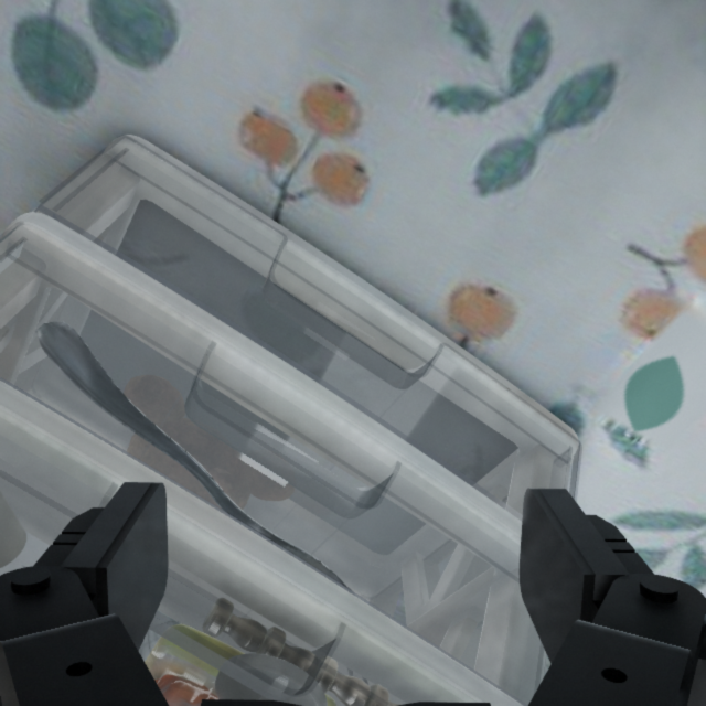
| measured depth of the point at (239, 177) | 29.8 cm |
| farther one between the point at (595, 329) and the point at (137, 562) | the point at (595, 329) |
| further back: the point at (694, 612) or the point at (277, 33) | the point at (277, 33) |
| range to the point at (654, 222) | 26.3 cm |
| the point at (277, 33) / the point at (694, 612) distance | 21.8 cm |
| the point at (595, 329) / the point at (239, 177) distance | 14.0 cm |
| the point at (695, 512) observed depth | 33.3 cm |
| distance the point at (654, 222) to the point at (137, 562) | 20.1 cm |
